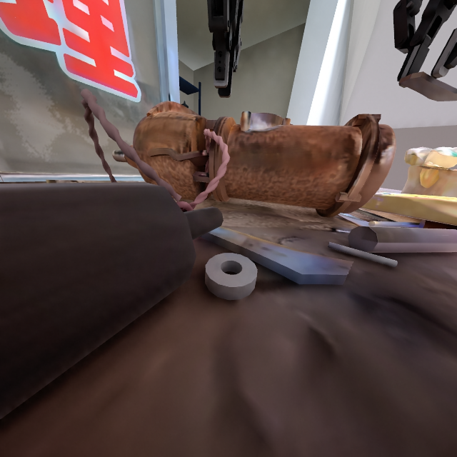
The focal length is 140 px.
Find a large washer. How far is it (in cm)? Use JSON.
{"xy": [239, 266], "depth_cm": 9.4}
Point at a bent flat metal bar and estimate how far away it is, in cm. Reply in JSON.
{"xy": [326, 270], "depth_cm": 9.6}
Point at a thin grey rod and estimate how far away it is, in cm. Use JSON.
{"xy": [353, 252], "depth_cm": 13.2}
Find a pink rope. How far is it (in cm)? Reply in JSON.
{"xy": [146, 169], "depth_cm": 9.9}
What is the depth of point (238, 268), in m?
0.095
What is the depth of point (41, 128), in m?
0.419
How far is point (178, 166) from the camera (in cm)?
22.3
